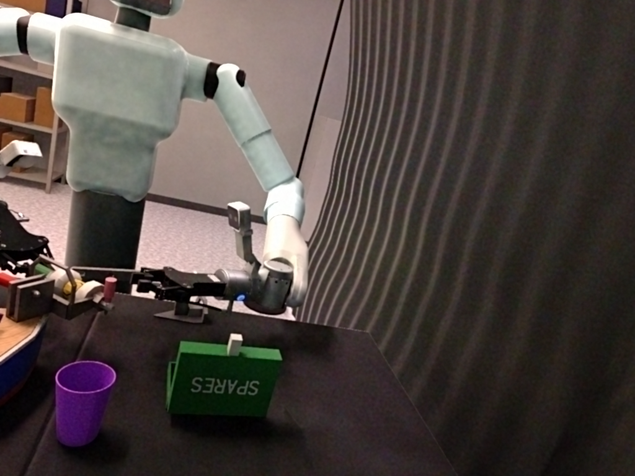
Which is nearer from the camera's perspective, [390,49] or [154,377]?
[154,377]

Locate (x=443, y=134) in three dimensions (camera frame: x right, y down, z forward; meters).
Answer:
(0.391, -0.322, 1.426)

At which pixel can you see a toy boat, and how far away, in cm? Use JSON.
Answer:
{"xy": [25, 311], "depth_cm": 60.3}

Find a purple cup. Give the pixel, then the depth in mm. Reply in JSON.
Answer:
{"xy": [76, 404], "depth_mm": 514}

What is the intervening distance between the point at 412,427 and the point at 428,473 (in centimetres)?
10.1

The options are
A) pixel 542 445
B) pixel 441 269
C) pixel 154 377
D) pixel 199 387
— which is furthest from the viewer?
pixel 441 269

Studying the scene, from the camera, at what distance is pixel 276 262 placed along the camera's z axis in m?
0.899

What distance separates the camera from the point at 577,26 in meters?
0.896

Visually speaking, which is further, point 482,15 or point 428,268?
point 428,268

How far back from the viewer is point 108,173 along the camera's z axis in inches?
41.46

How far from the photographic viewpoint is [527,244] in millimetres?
978

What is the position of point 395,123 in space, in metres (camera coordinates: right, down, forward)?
(0.308, -0.455, 1.811)

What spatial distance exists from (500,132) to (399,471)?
0.844 m

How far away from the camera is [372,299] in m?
1.732

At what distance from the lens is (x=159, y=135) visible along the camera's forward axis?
3.410 ft

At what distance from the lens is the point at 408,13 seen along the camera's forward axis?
1693 mm

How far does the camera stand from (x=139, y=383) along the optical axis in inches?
26.74

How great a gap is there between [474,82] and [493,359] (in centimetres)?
74.4

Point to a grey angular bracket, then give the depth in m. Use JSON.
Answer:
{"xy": [196, 312], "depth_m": 0.907}

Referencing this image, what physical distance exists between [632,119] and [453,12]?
766 millimetres
